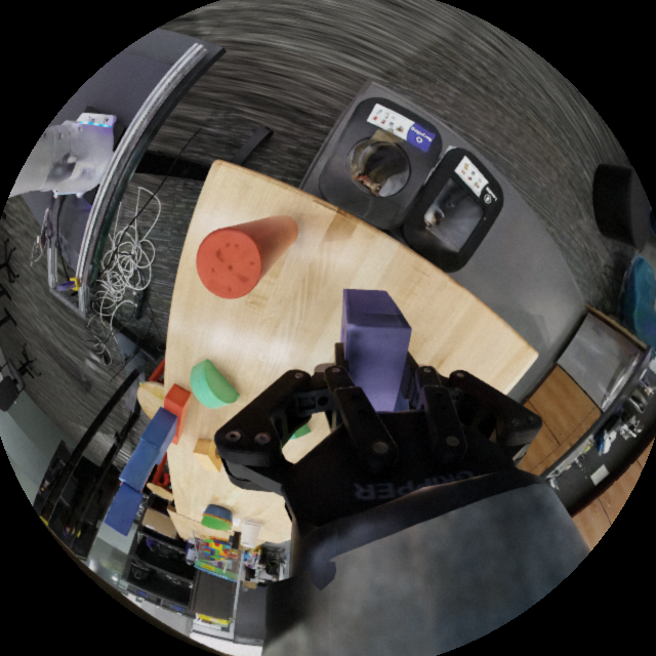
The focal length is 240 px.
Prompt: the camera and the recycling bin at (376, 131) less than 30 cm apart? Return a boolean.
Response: false

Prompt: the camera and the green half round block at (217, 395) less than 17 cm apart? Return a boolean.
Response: false

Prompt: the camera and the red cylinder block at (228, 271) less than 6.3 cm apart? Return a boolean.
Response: false

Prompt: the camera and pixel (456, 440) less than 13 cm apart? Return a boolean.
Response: true

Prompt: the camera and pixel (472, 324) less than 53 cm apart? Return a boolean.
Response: true

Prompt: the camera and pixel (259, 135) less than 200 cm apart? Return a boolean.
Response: true

